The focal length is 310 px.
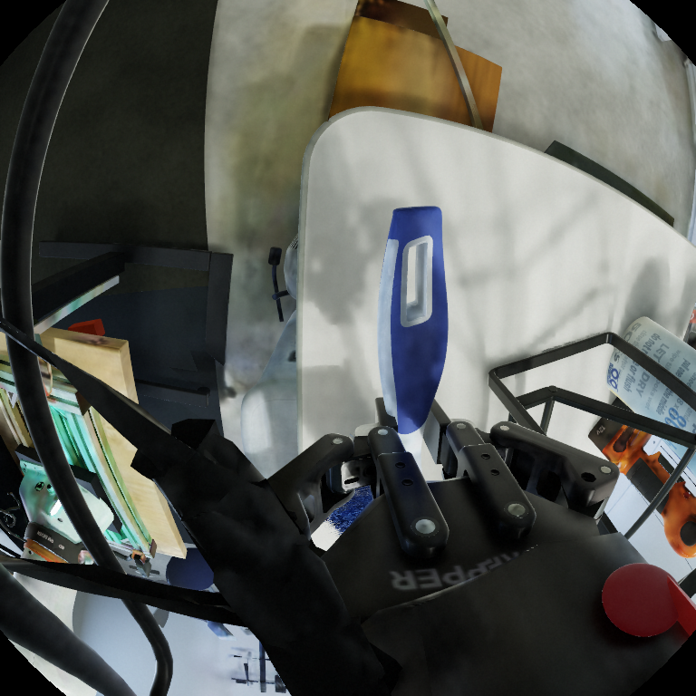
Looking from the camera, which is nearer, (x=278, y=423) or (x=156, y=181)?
(x=278, y=423)

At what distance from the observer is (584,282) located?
0.759ft

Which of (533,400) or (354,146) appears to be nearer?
(354,146)

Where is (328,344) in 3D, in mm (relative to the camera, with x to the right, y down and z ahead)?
(-15, -2, 233)

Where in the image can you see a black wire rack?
(654, 369)

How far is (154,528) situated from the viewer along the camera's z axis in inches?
20.12

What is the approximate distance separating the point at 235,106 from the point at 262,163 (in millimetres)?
239

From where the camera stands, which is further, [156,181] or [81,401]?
[156,181]

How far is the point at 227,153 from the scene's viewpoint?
0.828m

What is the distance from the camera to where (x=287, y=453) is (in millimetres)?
634

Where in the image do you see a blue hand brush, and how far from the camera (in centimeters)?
(402, 361), 12.1 centimeters

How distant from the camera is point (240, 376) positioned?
1.218 metres

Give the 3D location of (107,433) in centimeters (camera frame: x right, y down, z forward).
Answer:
(-38.7, 13.8, 37.8)

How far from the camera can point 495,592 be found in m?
0.030

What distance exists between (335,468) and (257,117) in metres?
1.084

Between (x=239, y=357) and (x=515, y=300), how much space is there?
1108 mm

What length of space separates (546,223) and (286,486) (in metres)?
0.260

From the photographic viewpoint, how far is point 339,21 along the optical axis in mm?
626

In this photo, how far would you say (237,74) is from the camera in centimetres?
69.4
